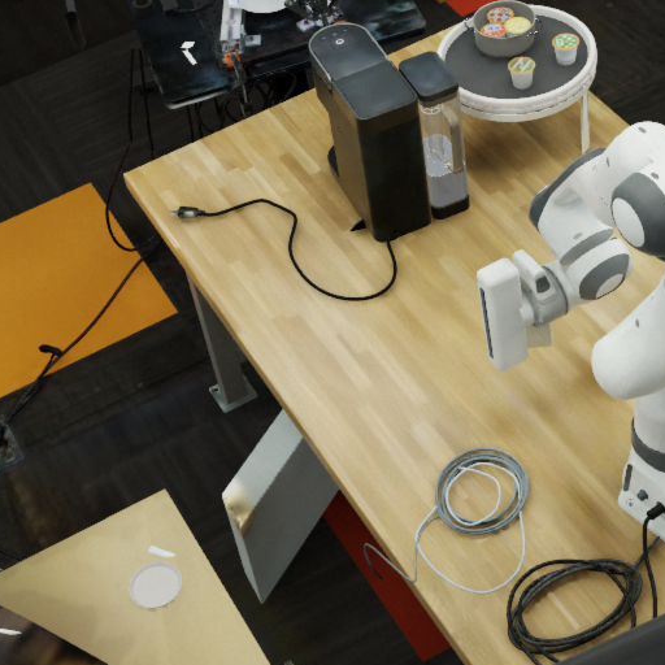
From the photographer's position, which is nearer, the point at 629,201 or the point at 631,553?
the point at 629,201

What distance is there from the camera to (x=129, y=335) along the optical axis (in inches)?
152.02

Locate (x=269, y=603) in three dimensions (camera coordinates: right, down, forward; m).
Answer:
(-0.136, 0.583, 3.267)

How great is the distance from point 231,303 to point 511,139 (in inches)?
26.52

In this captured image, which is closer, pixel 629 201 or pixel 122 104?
pixel 629 201

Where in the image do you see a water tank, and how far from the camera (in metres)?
(440, 120), 2.750 metres

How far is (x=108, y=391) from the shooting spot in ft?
12.276

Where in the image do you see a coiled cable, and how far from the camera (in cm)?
(487, 456), 251.9 cm

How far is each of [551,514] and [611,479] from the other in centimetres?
11.8

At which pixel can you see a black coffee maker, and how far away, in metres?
(396,166), 2.782 metres

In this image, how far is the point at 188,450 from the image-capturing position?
358.2 cm

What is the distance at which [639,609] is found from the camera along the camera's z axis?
2.300 metres

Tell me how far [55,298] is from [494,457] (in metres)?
1.805

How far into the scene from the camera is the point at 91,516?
348.8 centimetres

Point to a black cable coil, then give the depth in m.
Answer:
[586, 638], 2.260 m

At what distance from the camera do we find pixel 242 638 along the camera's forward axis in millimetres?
2258

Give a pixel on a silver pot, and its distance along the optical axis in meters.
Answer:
(501, 52), 2.909 meters

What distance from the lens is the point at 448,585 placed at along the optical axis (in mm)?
2373

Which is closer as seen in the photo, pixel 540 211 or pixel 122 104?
pixel 540 211

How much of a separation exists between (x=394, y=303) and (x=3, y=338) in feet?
4.856

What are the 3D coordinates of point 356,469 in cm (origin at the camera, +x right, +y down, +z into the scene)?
(4.0, 23.0, 254.9)

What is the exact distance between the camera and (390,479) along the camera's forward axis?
252.5 cm
